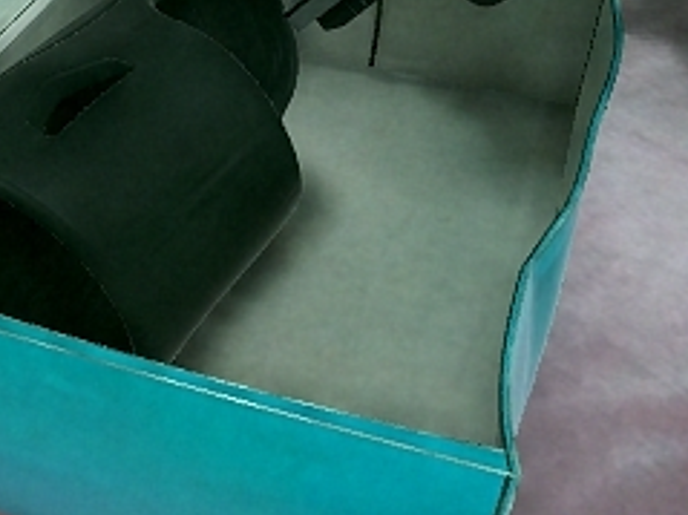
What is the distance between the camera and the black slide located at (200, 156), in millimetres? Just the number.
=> 300
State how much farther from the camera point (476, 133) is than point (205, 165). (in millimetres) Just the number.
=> 133
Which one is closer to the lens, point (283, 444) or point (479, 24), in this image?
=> point (283, 444)
